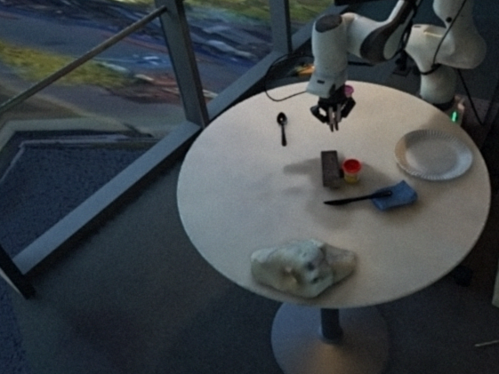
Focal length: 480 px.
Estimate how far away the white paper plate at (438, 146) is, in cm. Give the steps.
Physical size ≈ 22.3 cm
Edges: (394, 155), (473, 155)
Apparent size = 473 - 394 = 79 px
Depth = focal length * physical size / apparent size = 480 * 22.3 / 79 = 135.5 cm
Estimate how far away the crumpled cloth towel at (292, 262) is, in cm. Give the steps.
Physical size ≈ 22.3 cm
Edges: (256, 250), (341, 279)
Apparent size = sqrt((341 - 256)^2 + (279 - 250)^2) = 90 px
Depth = focal length * physical size / apparent size = 480 * 22.3 / 90 = 118.9 cm
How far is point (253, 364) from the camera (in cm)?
215.0
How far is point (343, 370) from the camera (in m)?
2.070
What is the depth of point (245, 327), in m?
2.284
